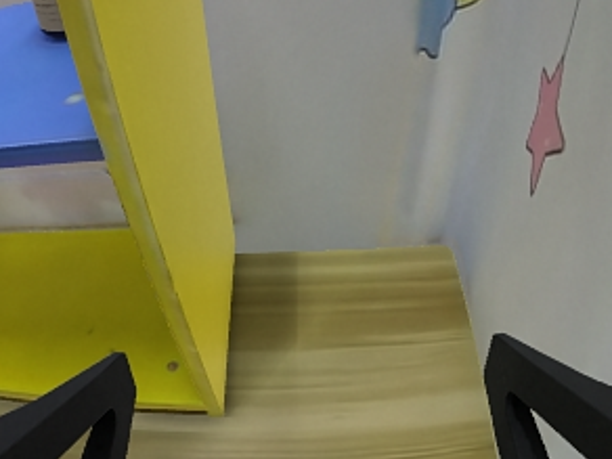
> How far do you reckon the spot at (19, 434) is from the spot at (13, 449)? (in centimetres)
0.4 cm.
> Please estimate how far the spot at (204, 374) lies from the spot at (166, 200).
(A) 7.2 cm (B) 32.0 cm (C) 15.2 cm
C
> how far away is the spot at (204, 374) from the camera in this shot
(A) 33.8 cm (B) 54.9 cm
A
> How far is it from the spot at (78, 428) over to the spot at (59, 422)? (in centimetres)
0.8 cm.
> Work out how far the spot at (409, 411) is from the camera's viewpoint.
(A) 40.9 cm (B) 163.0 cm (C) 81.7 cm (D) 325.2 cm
A
